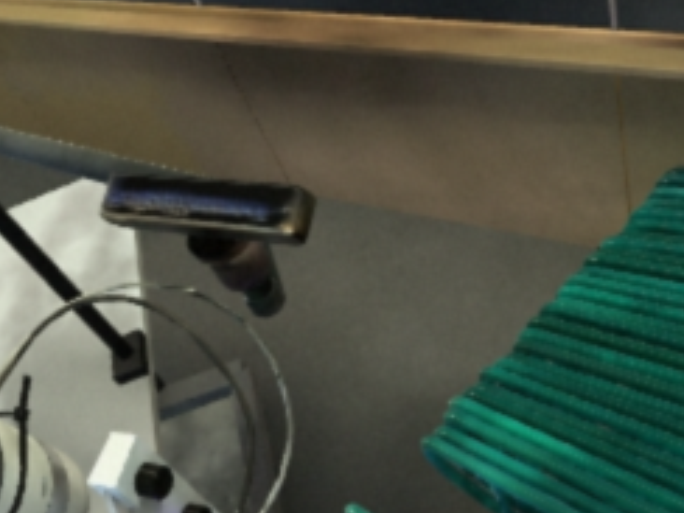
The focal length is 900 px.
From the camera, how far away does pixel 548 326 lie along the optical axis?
1.751ft

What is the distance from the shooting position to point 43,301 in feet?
5.617

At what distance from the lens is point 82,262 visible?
174.6cm

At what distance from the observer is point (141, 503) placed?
54.9 centimetres

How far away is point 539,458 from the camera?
455mm

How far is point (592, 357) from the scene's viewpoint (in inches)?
19.46

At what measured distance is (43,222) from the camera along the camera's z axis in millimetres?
1857

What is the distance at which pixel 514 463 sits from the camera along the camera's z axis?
1.524 ft
